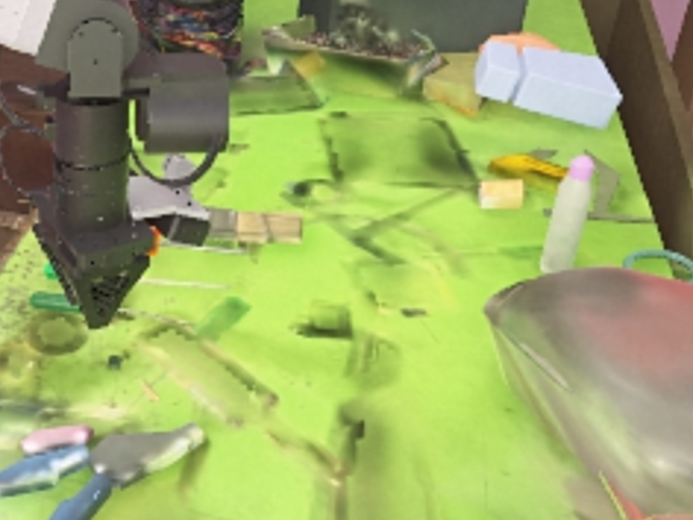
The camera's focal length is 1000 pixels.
Of the lilac box at (553, 92) and the bag at (673, 383), which sits deeper in the scene? Answer in JSON.

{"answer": "lilac box"}

Of the spot at (215, 486) and the spot at (342, 133), which sits deeper in the scene? Answer in JSON.

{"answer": "spot at (342, 133)"}

Of the spot at (353, 268) and the spot at (39, 374), which sits deeper in the scene? Answer in JSON.

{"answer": "spot at (353, 268)"}

